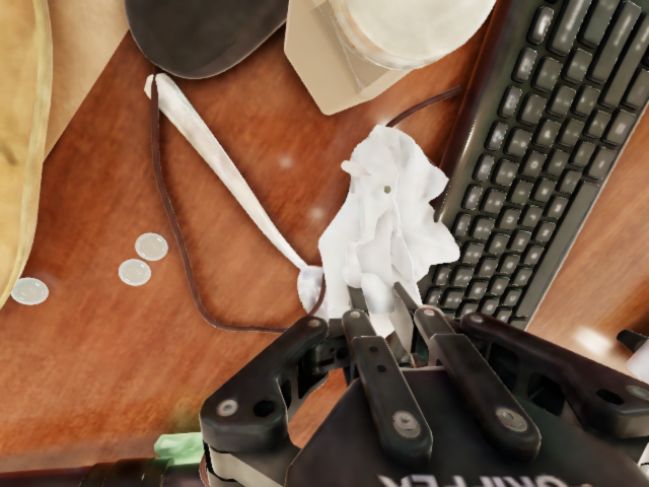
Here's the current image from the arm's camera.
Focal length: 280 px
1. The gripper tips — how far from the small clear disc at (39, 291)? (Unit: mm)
207 millimetres
